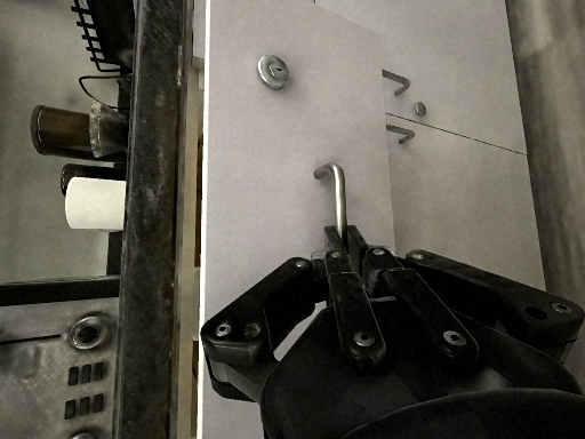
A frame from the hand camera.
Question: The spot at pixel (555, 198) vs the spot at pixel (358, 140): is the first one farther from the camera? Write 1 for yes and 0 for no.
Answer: 1

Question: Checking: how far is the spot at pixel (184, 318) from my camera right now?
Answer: about 260 millimetres

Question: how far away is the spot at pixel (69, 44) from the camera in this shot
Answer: about 740 millimetres

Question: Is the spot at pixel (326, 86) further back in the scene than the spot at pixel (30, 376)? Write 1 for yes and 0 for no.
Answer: 0

